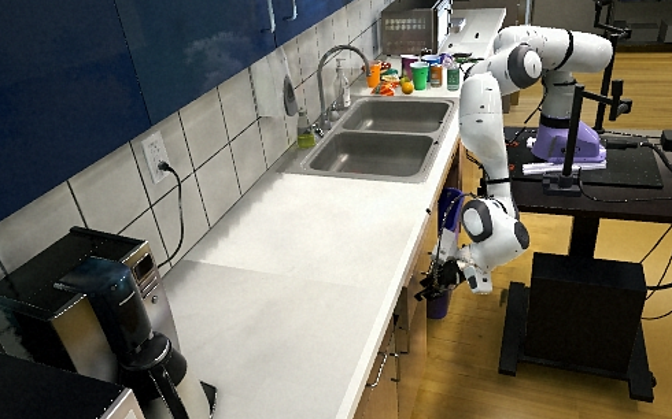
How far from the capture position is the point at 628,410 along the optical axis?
1888 millimetres

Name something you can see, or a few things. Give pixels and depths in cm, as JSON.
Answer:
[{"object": "dish soap bottle", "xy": [306, 141], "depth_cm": 202.4}]

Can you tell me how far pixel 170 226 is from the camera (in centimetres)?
141.4

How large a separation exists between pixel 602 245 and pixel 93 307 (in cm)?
261.9

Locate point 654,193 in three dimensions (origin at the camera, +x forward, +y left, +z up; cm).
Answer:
(153.5, -93.5, 4.6)

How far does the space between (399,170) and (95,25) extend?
1542mm

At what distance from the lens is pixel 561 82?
1.60 m

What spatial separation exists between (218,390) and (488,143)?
865 millimetres

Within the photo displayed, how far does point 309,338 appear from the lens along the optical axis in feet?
3.79

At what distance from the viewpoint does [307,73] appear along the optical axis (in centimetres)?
217.2

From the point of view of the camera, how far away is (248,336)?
1.18 meters

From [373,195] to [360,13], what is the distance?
1.43 m

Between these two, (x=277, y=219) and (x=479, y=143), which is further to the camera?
(x=277, y=219)

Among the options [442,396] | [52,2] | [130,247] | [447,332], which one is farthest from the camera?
[447,332]

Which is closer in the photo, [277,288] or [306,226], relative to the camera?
[277,288]

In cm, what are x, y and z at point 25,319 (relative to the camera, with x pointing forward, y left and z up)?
(76.7, 46.5, -16.5)

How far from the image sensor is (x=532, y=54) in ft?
4.30

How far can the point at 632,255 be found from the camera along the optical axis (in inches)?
103.74
